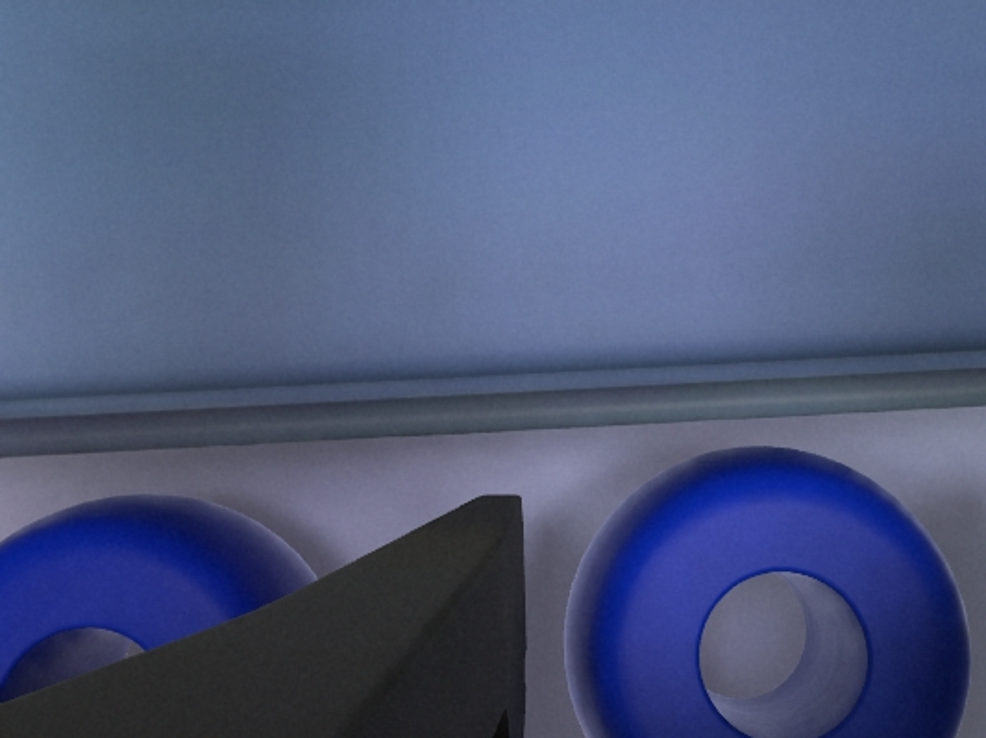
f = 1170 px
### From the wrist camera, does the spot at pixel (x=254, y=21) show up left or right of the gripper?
left

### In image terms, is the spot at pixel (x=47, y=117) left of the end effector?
yes

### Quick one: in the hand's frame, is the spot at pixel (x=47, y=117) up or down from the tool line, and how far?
up: 25 millimetres

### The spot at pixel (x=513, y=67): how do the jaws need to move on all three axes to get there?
left: 23 millimetres, up: 29 millimetres and forward: 34 millimetres

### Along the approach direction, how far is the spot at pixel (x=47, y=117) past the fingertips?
32 millimetres

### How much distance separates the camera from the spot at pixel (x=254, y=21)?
99 millimetres

